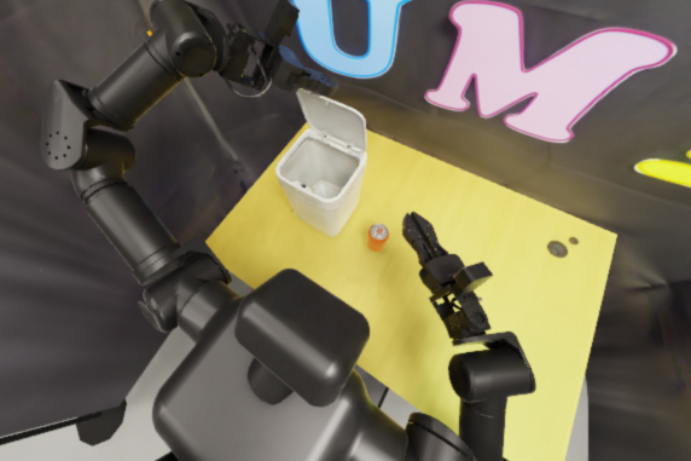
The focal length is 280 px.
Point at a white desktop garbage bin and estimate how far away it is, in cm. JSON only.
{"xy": [320, 190], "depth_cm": 109.4}
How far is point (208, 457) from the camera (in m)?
0.335
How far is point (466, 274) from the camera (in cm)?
49.1
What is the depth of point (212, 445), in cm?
34.0
